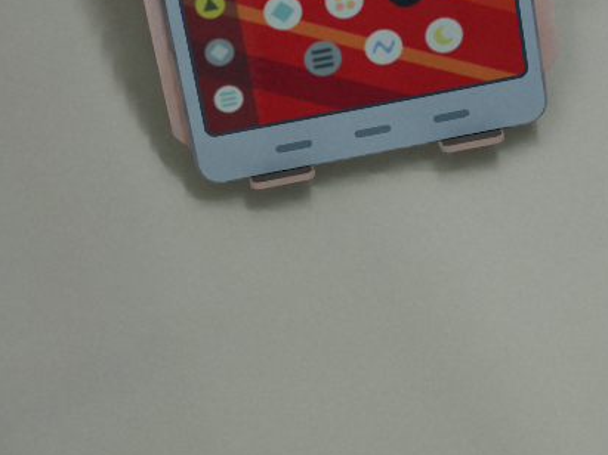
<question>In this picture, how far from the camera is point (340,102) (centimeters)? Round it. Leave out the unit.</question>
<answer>110</answer>
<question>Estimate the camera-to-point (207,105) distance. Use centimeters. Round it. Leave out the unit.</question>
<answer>110</answer>
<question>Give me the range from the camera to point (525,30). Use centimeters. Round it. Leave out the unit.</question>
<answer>110</answer>
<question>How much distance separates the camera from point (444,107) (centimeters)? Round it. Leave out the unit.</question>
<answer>111</answer>
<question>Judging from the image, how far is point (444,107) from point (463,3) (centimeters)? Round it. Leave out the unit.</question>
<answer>4</answer>
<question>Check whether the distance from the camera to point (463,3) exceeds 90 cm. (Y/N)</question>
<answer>Y.</answer>
